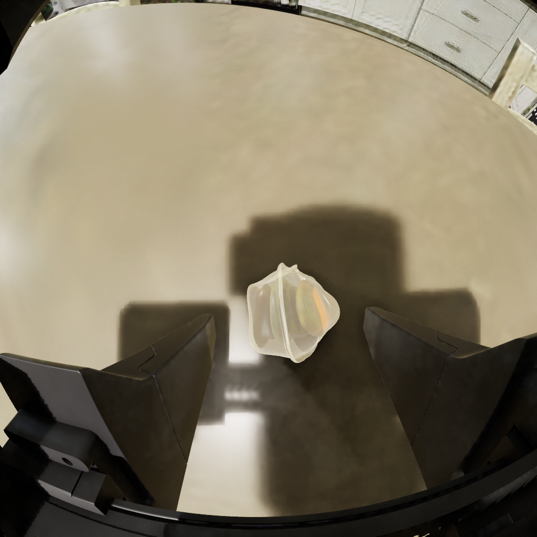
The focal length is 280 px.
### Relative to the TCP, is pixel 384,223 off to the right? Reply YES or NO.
YES

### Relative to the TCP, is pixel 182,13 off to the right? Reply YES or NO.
NO

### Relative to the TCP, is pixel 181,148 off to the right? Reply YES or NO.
NO

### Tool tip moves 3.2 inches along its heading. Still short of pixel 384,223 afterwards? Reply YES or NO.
NO

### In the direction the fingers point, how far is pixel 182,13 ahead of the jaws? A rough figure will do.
18 centimetres

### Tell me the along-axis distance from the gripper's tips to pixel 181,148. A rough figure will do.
7 centimetres

